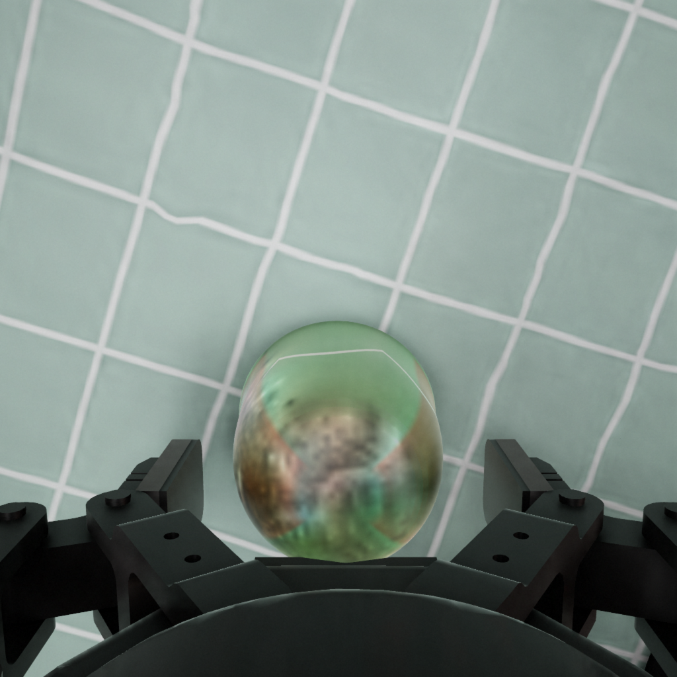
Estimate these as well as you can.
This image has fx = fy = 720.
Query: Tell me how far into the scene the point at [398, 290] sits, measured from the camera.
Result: Roughly 213 mm from the viewpoint.
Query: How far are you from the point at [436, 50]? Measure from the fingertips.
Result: About 119 mm straight-line.
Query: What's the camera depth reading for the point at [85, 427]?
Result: The depth is 224 mm.
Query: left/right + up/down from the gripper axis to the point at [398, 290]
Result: Shift it 17 mm right and 44 mm up.
